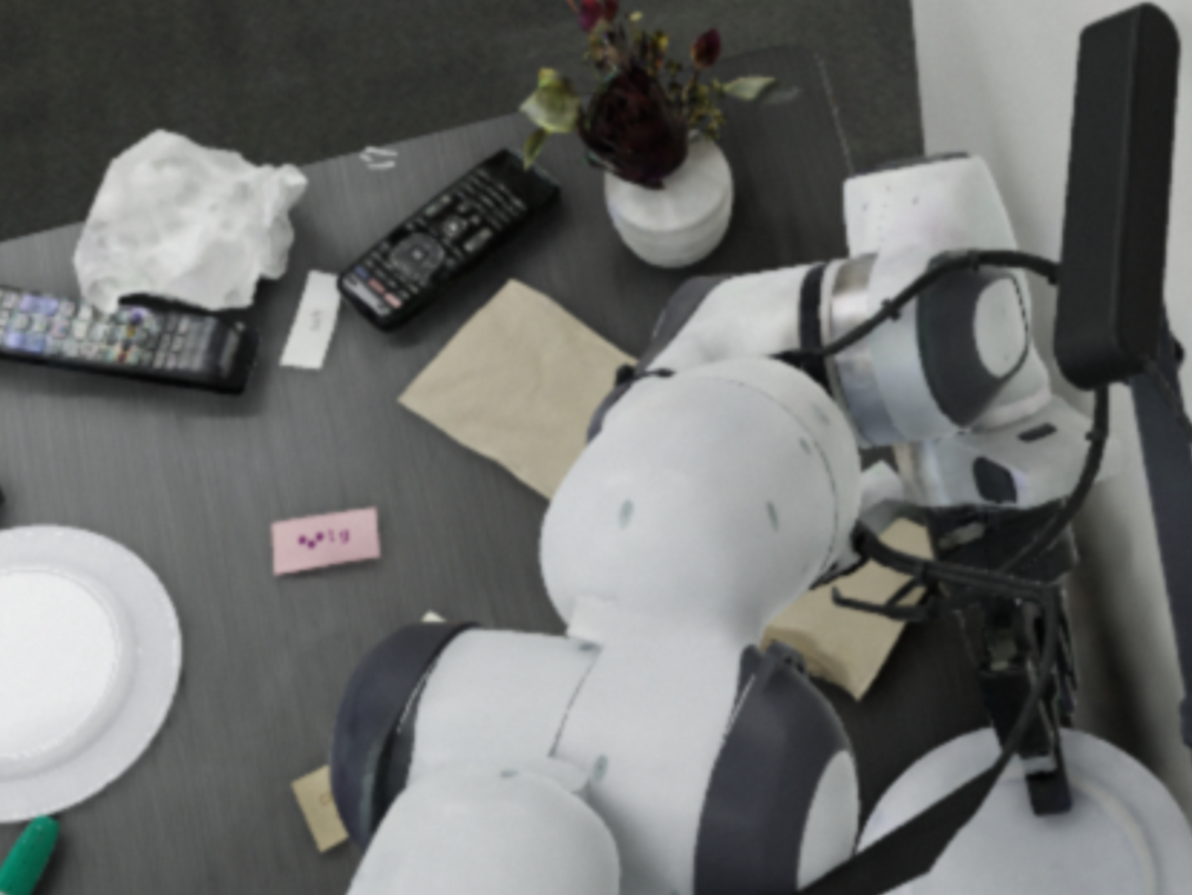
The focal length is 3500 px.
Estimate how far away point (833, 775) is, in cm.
138.1
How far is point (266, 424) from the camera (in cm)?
207.3
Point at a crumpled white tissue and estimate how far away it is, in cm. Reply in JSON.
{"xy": [182, 202], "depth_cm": 210.7}
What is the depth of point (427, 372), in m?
2.074
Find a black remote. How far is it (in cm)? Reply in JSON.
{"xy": [407, 269], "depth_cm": 209.3}
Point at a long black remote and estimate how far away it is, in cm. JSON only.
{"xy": [139, 332], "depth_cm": 208.8}
